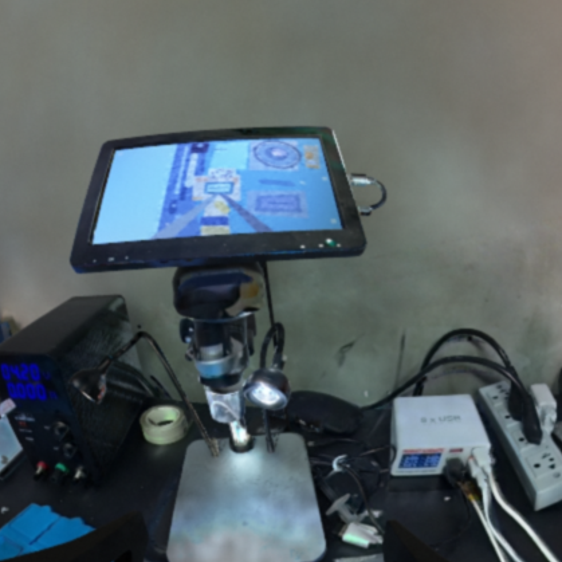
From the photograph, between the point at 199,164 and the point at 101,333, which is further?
the point at 101,333

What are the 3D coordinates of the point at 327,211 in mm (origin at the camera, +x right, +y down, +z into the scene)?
(29, -44, 226)

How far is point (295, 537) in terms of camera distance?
0.23m

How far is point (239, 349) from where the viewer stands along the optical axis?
0.757ft

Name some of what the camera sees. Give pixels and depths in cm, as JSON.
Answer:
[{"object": "microscope", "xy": [223, 183], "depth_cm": 23.3}, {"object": "white usb charging station", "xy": [420, 452], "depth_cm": 27.7}]

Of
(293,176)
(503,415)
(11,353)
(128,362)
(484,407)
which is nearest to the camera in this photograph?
(293,176)

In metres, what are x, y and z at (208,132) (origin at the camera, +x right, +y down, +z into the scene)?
(-0.054, -0.110, 0.254)

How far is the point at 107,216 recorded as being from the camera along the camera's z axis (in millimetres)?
216

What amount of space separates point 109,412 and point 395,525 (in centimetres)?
34.0

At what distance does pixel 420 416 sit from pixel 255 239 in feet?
0.80

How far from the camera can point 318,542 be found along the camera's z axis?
0.714 feet

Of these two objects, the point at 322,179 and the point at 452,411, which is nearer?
the point at 322,179

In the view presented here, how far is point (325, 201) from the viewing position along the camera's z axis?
0.23m

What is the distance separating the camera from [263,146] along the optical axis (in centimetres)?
25.2

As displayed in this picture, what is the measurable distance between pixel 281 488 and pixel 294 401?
13.4 centimetres

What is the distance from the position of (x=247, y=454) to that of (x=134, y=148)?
0.937 ft

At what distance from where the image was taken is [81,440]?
0.28 metres

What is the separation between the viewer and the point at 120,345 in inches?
15.80
